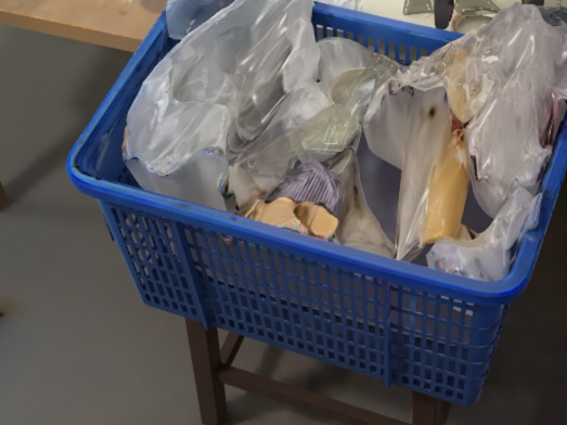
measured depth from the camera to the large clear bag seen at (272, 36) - 4.8 ft
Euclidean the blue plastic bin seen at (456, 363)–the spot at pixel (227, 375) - 1.9 ft
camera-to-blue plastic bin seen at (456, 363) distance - 4.5 ft
